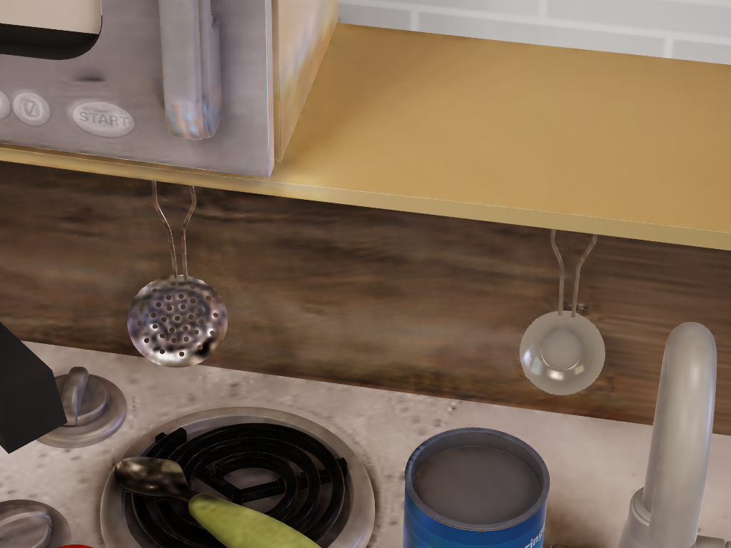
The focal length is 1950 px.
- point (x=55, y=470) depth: 98 cm
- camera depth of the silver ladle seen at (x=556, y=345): 94 cm
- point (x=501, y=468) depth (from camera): 88 cm
